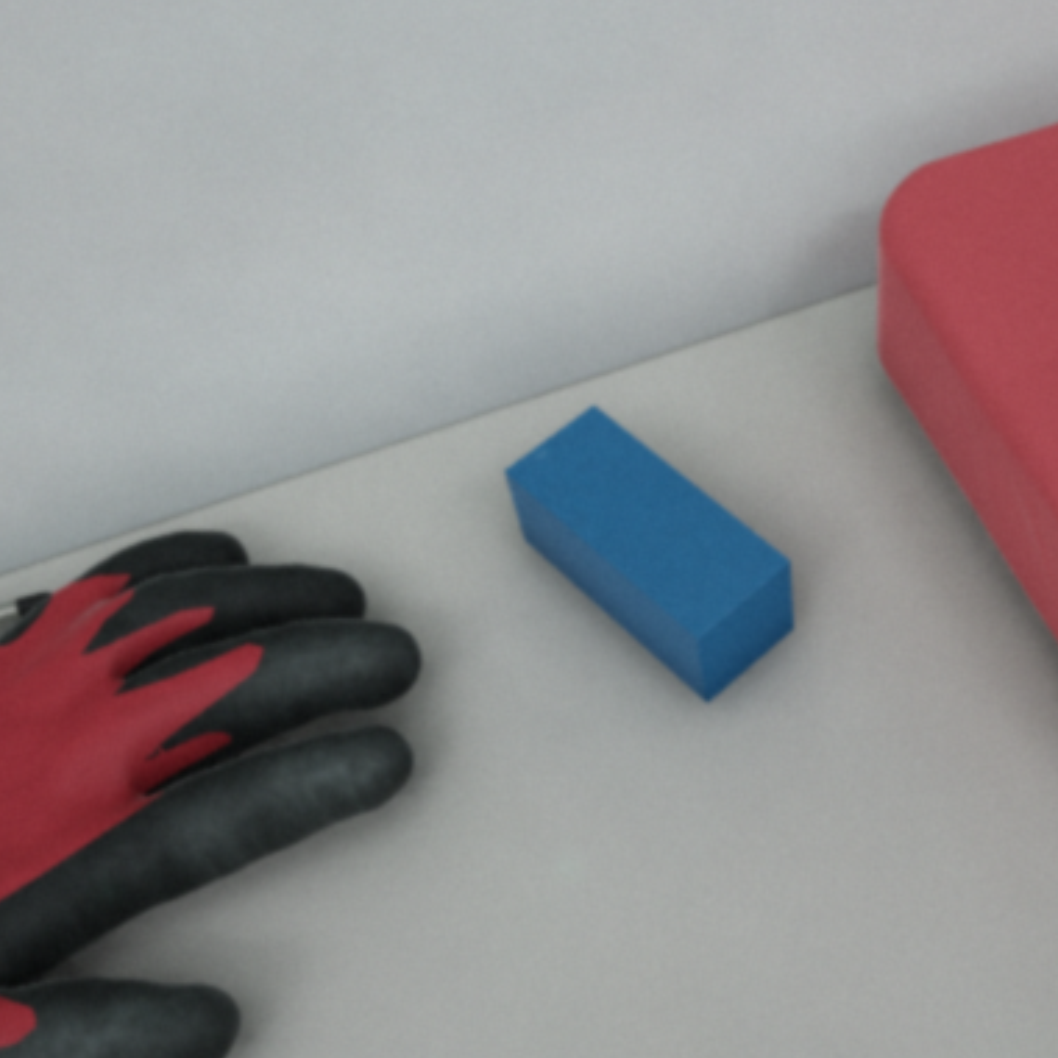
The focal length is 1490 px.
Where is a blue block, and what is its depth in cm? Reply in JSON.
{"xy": [647, 530], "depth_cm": 41.9}
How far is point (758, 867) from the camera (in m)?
0.39
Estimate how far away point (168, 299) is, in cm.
42.2
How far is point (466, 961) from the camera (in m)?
0.38
